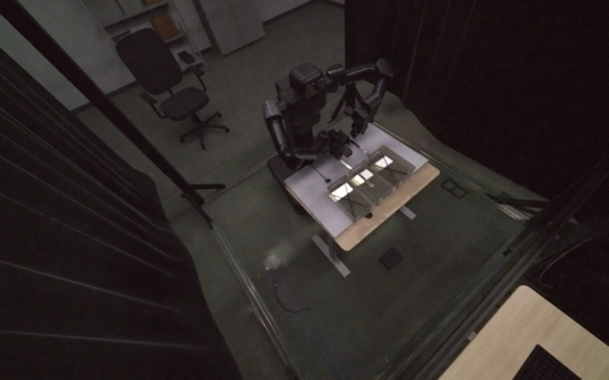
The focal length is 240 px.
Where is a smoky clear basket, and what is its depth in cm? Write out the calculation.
Location: (394, 161)
Opposite edges: (376, 149), (407, 179)
Span in pixels = √((407 − 376)² + (179 − 149)²) = 43 px
True span ≈ 27.2 cm
Depth = focal length × true span / span in pixels = 240 × 27.2 / 43 = 151.8 cm
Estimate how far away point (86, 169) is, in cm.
162.0
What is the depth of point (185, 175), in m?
2.618
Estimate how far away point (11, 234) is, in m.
0.794
